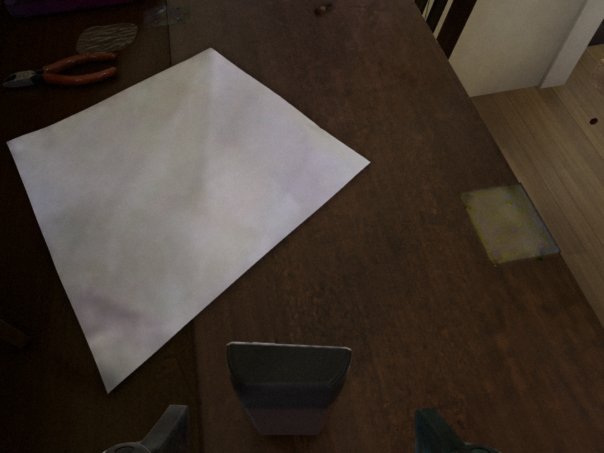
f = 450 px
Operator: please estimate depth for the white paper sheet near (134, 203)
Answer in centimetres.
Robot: 42.9 cm
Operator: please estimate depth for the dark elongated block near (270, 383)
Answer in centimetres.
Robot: 18.8 cm
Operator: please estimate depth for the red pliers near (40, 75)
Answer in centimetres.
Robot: 51.6 cm
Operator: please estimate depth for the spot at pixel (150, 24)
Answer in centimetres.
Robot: 58.0 cm
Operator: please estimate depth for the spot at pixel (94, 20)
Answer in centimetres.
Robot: 58.8 cm
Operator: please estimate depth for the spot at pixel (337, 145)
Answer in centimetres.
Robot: 47.1 cm
